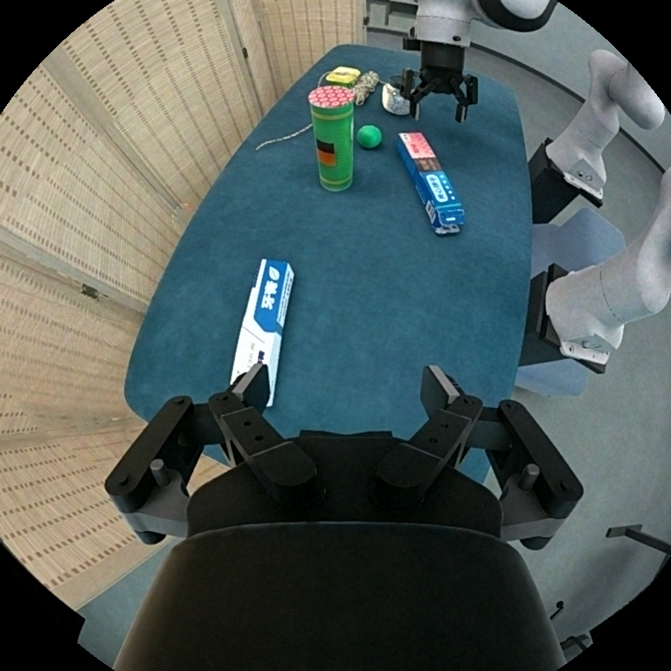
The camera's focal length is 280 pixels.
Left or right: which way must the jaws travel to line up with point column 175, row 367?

left

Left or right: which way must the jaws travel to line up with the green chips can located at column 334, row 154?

left

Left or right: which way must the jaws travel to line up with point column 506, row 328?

right

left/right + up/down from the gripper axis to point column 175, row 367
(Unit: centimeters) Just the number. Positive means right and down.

[-30.6, 11.5]

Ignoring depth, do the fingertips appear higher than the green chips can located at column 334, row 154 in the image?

no

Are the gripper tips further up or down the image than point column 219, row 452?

up

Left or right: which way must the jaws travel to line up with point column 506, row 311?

right

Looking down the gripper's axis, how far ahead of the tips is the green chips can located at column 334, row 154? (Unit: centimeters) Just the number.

32.1

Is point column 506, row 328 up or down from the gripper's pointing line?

down

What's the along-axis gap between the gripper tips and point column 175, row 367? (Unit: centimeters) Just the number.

25.7

